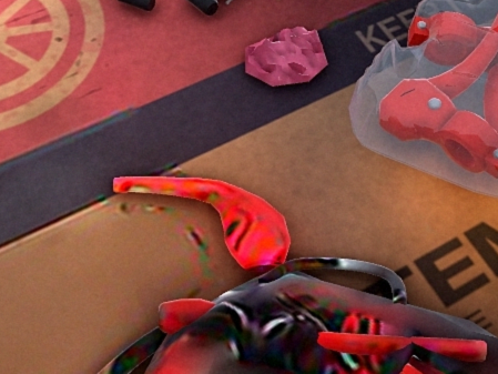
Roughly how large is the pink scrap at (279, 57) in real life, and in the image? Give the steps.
True size ≈ 5.6 cm
Edges: (245, 64), (323, 50)
Size in the image = √((323 - 245)² + (64 - 50)²) = 79 px
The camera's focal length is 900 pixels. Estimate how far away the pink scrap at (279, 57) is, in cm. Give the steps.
Distance from the camera = focal length · true size / size in the image = 900 · 5.6 / 79 = 63.8 cm
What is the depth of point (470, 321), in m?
0.503
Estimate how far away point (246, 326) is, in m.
0.453
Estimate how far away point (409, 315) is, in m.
0.471
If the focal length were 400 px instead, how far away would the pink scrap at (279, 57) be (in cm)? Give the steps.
Distance from the camera = focal length · true size / size in the image = 400 · 5.6 / 79 = 28.4 cm
